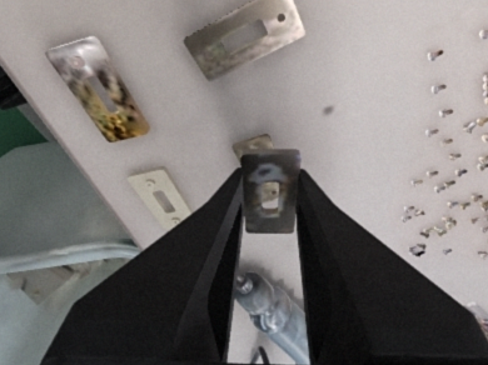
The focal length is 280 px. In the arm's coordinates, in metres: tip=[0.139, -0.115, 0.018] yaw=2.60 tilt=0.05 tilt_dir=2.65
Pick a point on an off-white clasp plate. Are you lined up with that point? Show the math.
Off-white clasp plate: pixel (149, 183)
Going straight down, the gripper lands at: (268, 141)
Gap right in the picture: about -0.065 m
Gap up in the picture: about -0.025 m
Picture right, in the arm's axes = (cos(yaw), sin(yaw)) = (cos(2.60), sin(2.60)) = (-0.857, 0.516)
Picture up, in the arm's axes = (-sin(yaw), cos(yaw)) = (-0.516, -0.857)
Move = gap right * picture right + gap up * picture up = -0.065 * (-0.857, 0.516) + (-0.025) * (-0.516, -0.857) = (0.069, -0.012) m
Goal = tip + move = (0.139, -0.115) + (0.069, -0.012) = (0.208, -0.127) m
Distance to move = sqrt(0.069^2 + (-0.012)^2) = 0.070 m
Lined up (within 0.02 m)? 0.070 >= 0.02, so no
